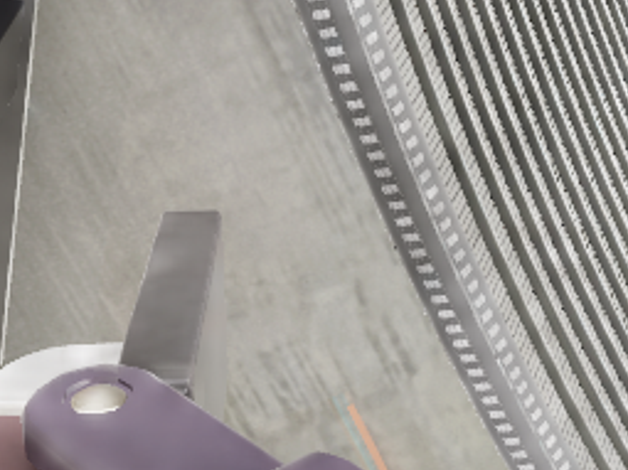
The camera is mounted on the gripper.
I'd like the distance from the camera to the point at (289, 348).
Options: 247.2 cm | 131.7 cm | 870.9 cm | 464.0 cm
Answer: 131.7 cm
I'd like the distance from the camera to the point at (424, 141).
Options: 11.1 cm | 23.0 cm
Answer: 23.0 cm
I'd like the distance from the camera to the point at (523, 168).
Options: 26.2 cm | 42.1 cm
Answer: 26.2 cm
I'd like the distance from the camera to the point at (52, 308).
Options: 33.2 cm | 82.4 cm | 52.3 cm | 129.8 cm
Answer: 129.8 cm
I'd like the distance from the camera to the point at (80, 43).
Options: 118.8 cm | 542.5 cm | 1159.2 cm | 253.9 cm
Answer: 118.8 cm
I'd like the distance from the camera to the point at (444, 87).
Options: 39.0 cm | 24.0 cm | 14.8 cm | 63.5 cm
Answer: 24.0 cm
